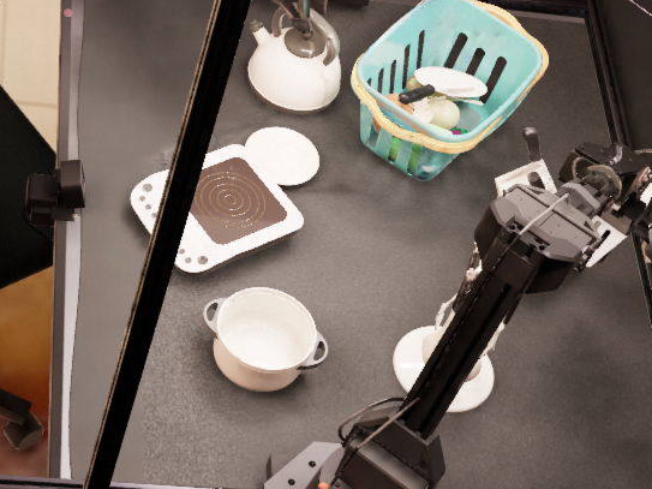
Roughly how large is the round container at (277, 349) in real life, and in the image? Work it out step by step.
Real span ~ 12.4 cm
Edges: (249, 288), (283, 387)
Span in the image = sqrt((283 - 249)**2 + (387 - 288)**2) = 105 px
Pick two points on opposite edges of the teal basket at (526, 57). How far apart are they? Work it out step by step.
Real span ~ 26.3 cm
Edges: (371, 150), (508, 13)
Span in the image = sqrt((508 - 371)**2 + (150 - 13)**2) = 194 px
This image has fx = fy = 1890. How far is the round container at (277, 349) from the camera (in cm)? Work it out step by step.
Depth = focal length * real span / span in the image = 1890 * 12.4 / 105 = 223.2 cm
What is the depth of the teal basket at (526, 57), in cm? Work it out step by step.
Depth = focal length * real span / span in the image = 1890 * 26.3 / 194 = 256.2 cm
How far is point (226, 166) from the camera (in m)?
2.37
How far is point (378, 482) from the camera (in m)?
1.96
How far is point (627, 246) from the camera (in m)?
2.44
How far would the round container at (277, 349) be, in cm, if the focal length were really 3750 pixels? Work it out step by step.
Depth = focal length * real span / span in the image = 3750 * 12.4 / 105 = 442.9 cm
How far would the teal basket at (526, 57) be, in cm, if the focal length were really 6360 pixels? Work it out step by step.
Depth = focal length * real span / span in the image = 6360 * 26.3 / 194 = 862.2 cm
